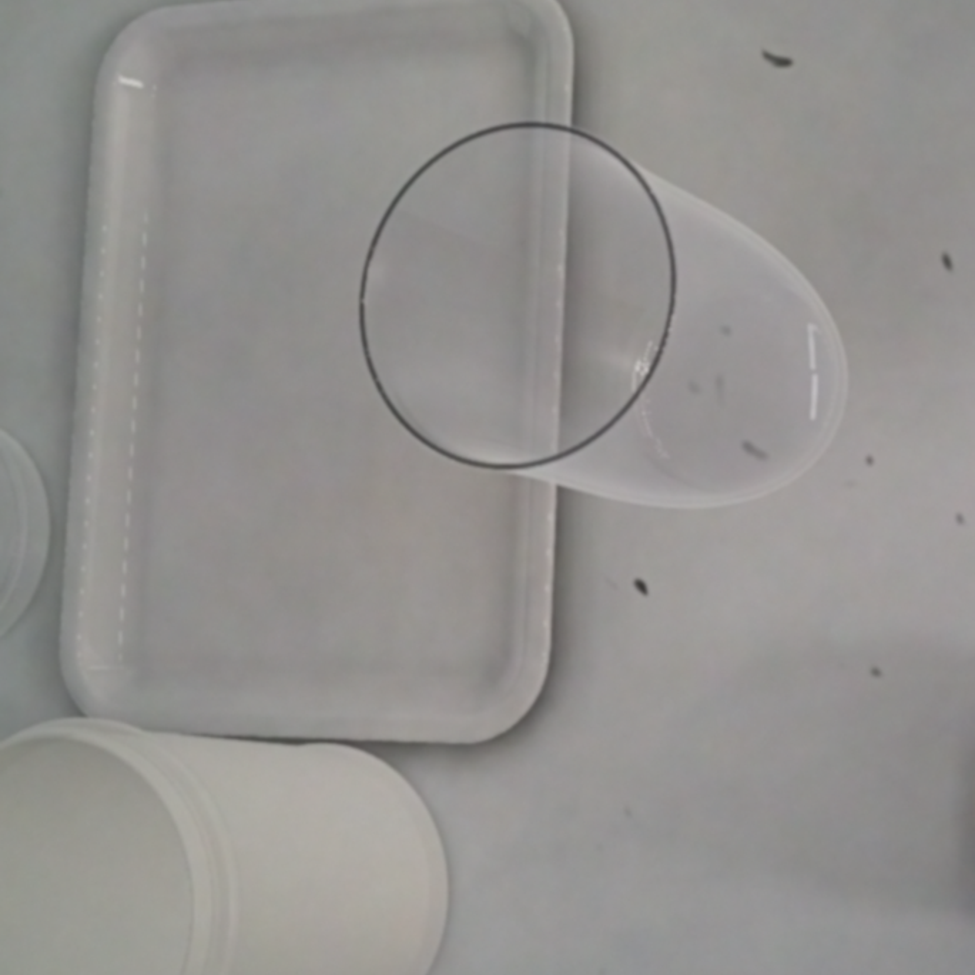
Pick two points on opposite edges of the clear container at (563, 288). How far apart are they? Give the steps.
Physical size: about 8.5 cm
Edges: (518, 474), (688, 193)
Apparent size = sqrt((688 - 518)^2 + (474 - 193)^2) = 328 px
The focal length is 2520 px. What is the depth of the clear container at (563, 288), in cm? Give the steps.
Depth = focal length * physical size / apparent size = 2520 * 8.5 / 328 = 65.3 cm
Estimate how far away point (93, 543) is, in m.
0.82
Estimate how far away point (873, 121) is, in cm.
75.0
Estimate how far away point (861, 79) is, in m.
0.75
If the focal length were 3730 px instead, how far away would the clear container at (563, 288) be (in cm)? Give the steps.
Depth = focal length * physical size / apparent size = 3730 * 8.5 / 328 = 96.7 cm
